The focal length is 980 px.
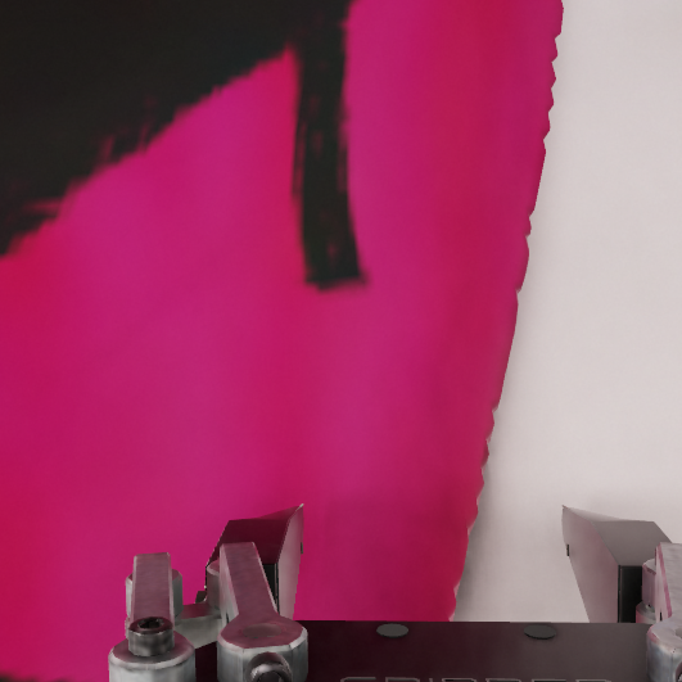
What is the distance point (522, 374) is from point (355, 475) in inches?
2.15

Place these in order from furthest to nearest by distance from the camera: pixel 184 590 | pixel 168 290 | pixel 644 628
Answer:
1. pixel 168 290
2. pixel 184 590
3. pixel 644 628

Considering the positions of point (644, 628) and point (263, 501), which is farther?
point (263, 501)

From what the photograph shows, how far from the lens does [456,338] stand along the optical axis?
257mm

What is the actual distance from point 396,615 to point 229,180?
0.402 ft

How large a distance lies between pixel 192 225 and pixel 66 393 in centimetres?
5.6

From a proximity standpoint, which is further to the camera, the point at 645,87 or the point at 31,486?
the point at 645,87

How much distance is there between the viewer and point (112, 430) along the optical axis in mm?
257

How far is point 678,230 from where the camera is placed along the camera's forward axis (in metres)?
0.27

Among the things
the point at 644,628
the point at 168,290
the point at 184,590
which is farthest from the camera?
the point at 168,290

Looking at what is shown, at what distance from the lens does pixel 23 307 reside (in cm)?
26.4

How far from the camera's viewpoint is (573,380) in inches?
10.41

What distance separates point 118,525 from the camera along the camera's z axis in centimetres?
24.8

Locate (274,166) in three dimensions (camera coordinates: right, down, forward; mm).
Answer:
(-18, -48, 270)

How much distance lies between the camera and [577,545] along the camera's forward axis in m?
0.21

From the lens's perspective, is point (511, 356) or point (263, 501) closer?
point (263, 501)

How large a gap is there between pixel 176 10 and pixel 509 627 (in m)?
0.21

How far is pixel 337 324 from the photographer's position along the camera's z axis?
25.7 cm

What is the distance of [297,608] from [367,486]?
0.112 feet

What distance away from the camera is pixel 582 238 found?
0.897 ft

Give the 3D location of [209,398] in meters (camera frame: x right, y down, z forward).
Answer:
(-0.034, 0.015, 0.255)

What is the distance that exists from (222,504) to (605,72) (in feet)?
0.54

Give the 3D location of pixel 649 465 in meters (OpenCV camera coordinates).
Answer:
(0.080, 0.033, 0.259)
